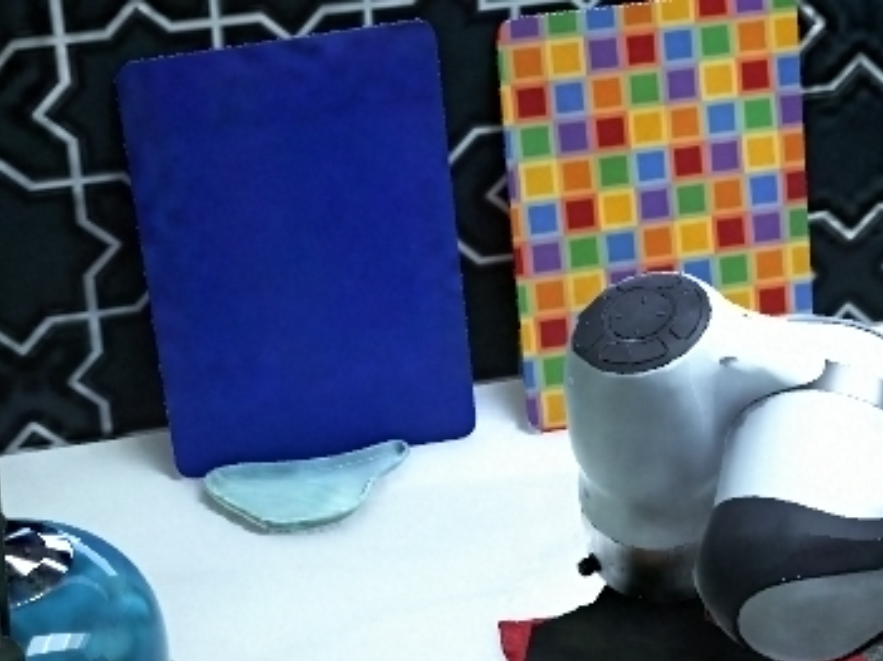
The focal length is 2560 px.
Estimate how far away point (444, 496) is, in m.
1.86
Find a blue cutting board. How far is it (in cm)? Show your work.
Location: (290, 237)
Edges: (146, 272), (454, 226)
Apparent size = sqrt((454 - 146)^2 + (272 - 226)^2) = 311 px
Actual size ≈ 22.7 cm
Depth = focal length * actual size / apparent size = 2560 * 22.7 / 311 = 186.9 cm
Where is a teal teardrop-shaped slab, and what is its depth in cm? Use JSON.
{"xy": [290, 486], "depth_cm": 186.0}
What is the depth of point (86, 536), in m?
1.54
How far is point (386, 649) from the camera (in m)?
1.69
